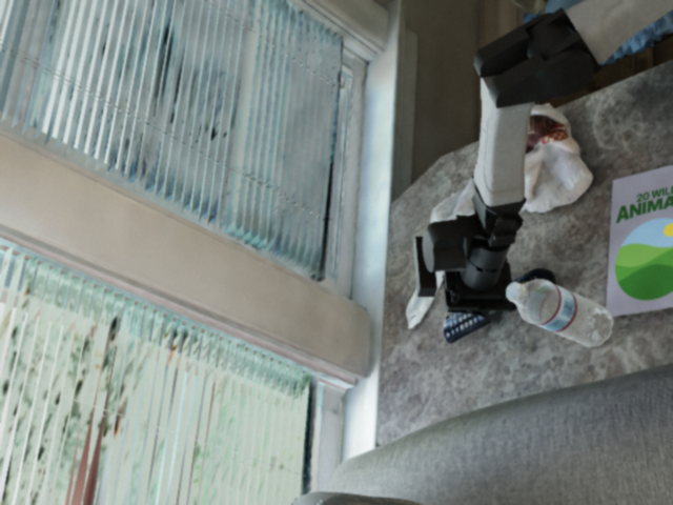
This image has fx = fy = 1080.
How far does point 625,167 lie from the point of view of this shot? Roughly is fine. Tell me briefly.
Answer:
The image puts point 625,167 at a depth of 1.7 meters.
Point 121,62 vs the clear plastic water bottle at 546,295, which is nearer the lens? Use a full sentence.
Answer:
Checking point 121,62 against the clear plastic water bottle at 546,295, the one with less depth is the clear plastic water bottle at 546,295.
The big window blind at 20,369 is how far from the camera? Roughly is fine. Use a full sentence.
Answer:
The estimated depth of the big window blind at 20,369 from the camera is 1.5 meters.
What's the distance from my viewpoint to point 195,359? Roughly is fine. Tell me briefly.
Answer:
Point 195,359 is at a depth of 1.7 meters.
